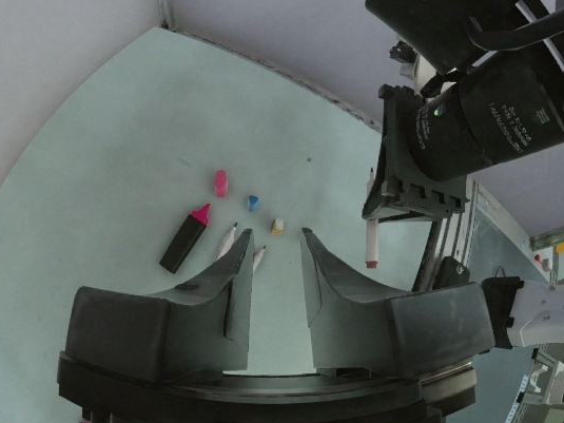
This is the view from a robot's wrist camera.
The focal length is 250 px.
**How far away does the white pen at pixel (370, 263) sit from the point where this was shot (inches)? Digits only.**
8.8

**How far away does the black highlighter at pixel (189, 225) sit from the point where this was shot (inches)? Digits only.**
11.4

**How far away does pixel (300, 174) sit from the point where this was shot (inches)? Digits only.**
14.0

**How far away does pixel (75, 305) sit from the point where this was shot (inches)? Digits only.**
1.3

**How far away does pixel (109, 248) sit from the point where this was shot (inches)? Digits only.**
10.8

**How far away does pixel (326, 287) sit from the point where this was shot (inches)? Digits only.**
3.1

